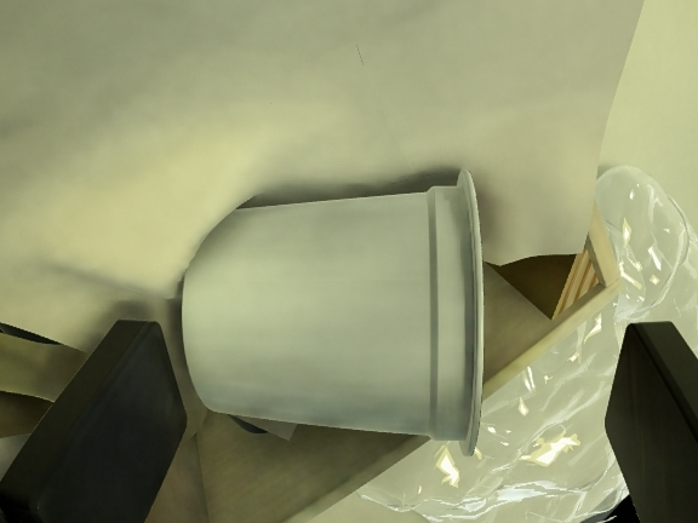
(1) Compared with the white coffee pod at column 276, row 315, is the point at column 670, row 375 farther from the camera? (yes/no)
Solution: No
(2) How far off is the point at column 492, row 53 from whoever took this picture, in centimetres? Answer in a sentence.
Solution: In this image, the depth of the point at column 492, row 53 is roughly 7.4 centimeters.
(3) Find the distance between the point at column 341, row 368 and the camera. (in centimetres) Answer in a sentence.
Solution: The distance from the camera to the point at column 341, row 368 is 8.0 centimeters.
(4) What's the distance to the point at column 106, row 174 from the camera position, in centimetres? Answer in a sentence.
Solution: The distance between the camera and the point at column 106, row 174 comes out to 7.6 centimeters.
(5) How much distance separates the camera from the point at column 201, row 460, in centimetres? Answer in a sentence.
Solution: In this image, the depth of the point at column 201, row 460 is roughly 14.4 centimeters.
